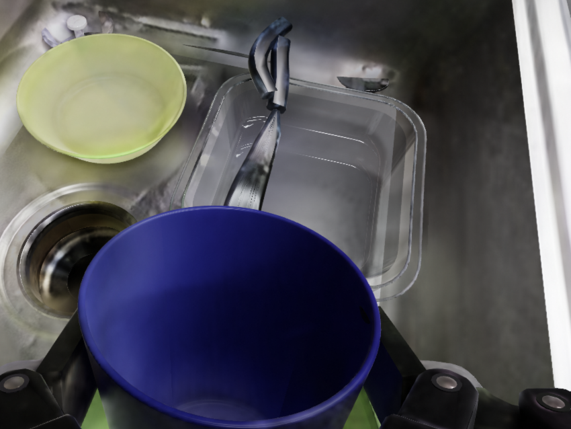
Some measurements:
Query: How far are you from the yellow green bowl at column 95, row 111? Measure from the fingertips.
[1] 0.131 meters
[2] 0.194 meters
[3] 0.285 meters
Result: [3]
Query: How far are you from the dark utensil at column 275, row 85? Measure from the fingertips.
[1] 0.497 meters
[2] 0.322 meters
[3] 0.209 meters
Result: [3]
